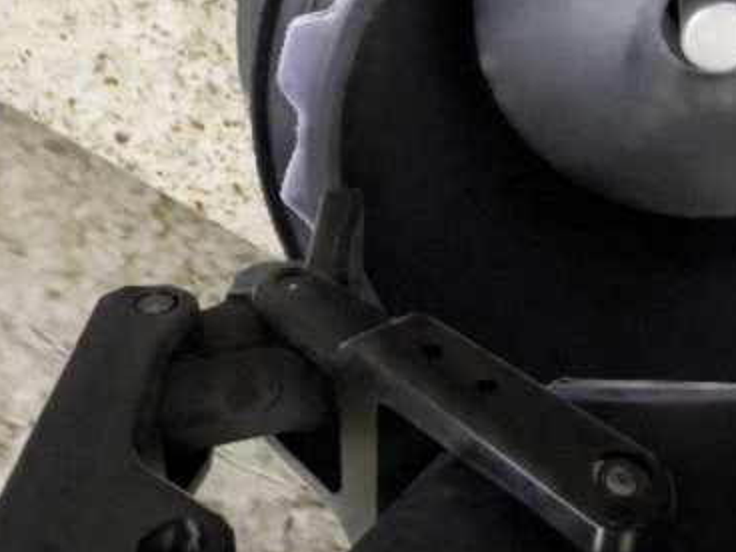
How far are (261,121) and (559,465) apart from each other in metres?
0.140

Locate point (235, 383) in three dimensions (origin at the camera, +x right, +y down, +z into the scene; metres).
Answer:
(-0.018, 0.015, 0.118)

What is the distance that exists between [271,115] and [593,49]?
0.417ft

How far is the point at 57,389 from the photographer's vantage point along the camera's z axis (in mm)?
97

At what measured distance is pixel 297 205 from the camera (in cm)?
19.8

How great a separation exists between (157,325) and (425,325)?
0.035 meters

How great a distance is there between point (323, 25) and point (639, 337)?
0.170 m

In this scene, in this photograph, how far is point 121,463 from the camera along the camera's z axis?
0.283 feet

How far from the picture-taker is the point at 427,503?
0.280 ft

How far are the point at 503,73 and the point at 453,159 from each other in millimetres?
36

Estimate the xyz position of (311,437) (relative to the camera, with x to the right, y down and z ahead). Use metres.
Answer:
(-0.008, 0.024, 0.126)

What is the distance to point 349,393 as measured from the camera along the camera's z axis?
0.102 m

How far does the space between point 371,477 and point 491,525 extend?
2.5cm

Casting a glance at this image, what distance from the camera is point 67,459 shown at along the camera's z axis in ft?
0.286

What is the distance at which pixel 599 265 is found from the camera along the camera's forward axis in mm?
304

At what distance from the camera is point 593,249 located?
31.0 centimetres

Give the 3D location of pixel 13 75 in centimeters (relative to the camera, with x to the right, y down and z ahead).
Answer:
(-19.4, -11.1, 46.3)

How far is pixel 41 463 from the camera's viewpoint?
87 mm
